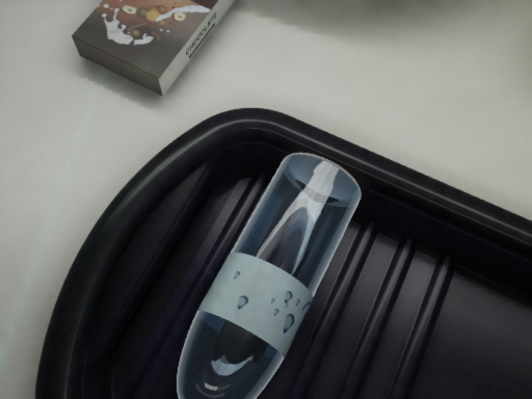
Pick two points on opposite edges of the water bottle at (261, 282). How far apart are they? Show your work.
Actual size ≈ 3.5 cm
Endpoints: (223, 264), (309, 305)
Size in pixels = √((309 − 223)² + (305 − 264)²) = 95 px
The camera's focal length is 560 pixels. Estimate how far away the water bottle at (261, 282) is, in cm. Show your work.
Distance from the camera = focal length × actual size / size in pixels = 560 × 3.5 / 95 = 20.6 cm
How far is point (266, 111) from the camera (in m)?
0.23
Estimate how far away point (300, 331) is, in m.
0.22
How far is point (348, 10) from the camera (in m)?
0.29
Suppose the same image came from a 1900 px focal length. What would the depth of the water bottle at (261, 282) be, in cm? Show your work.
Distance from the camera = focal length × actual size / size in pixels = 1900 × 3.5 / 95 = 70.0 cm
